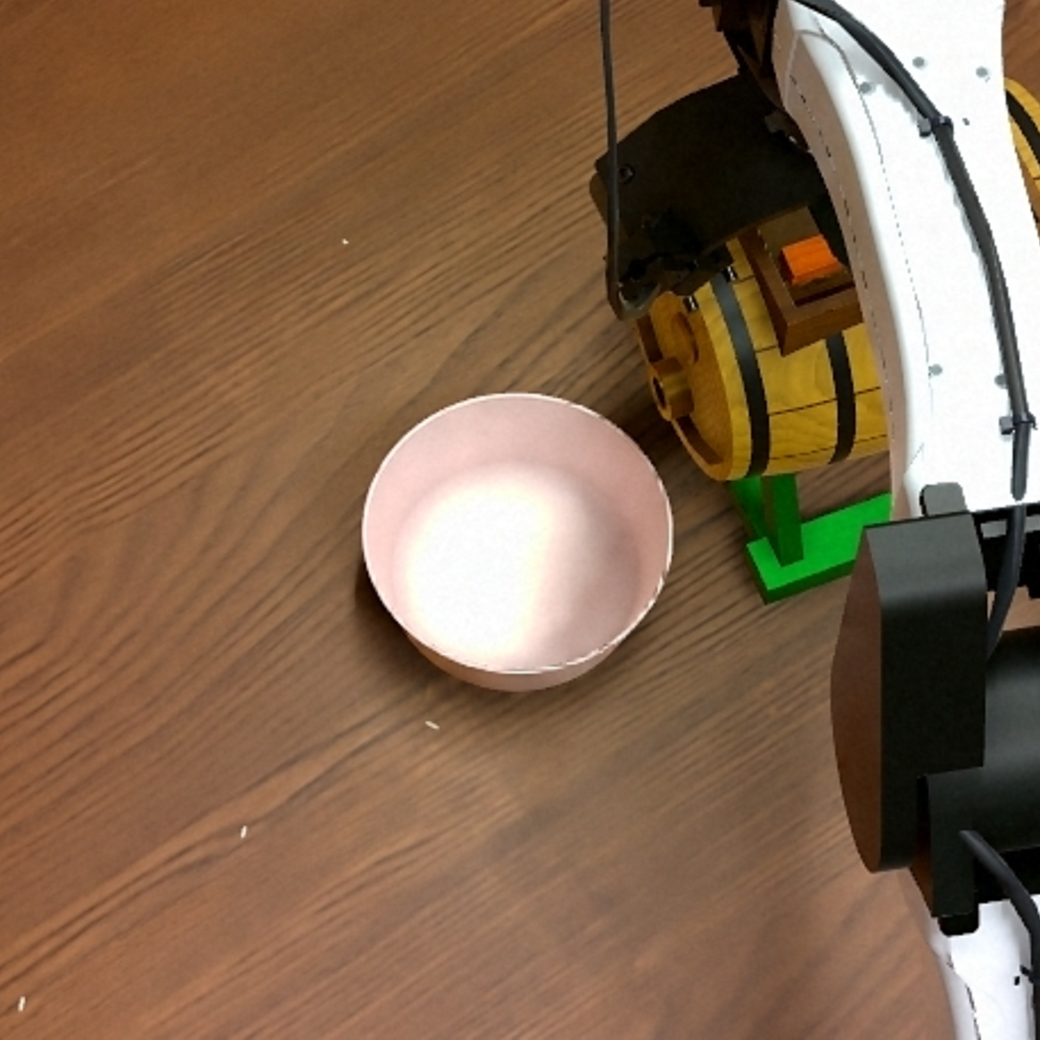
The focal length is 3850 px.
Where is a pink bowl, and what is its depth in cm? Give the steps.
Position in the image: (535, 492)
Opposite edges: (410, 430), (620, 640)
Apparent size = √((620 − 410)² + (640 − 430)²) = 297 px
Physical size ≈ 11.6 cm
Depth = focal length × physical size ÷ apparent size = 3850 × 11.6 ÷ 297 = 150.4 cm
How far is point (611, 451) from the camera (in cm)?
150.8
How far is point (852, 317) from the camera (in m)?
1.38
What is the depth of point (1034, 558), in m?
1.05
